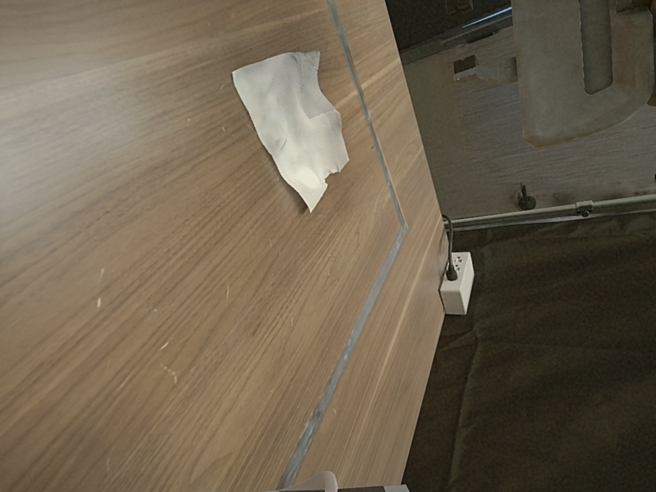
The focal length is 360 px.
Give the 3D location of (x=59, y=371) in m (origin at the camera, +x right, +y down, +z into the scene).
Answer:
(-0.147, 0.068, 0.195)

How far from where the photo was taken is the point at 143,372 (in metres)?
0.232

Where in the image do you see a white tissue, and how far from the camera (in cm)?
(286, 91), 37.5 cm

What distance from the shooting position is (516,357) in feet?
2.109

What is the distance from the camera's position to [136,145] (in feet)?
0.785

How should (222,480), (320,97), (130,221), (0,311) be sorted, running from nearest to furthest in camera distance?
(0,311), (130,221), (222,480), (320,97)

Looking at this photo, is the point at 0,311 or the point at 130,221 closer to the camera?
the point at 0,311

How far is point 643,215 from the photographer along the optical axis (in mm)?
780

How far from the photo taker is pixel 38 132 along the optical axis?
0.637ft

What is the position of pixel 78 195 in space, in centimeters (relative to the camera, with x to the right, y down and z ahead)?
(-14.6, -2.9, 20.8)

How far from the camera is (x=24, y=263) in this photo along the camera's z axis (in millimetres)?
185

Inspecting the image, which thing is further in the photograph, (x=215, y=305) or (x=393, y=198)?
(x=393, y=198)

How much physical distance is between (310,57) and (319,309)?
277 millimetres

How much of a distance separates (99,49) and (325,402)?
372 millimetres

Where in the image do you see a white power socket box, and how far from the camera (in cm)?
(453,294), 74.9 cm

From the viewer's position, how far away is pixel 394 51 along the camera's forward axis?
25.66 inches

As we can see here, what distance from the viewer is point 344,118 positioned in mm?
479

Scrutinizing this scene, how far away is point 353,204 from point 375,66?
254 mm

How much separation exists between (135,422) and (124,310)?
72 mm
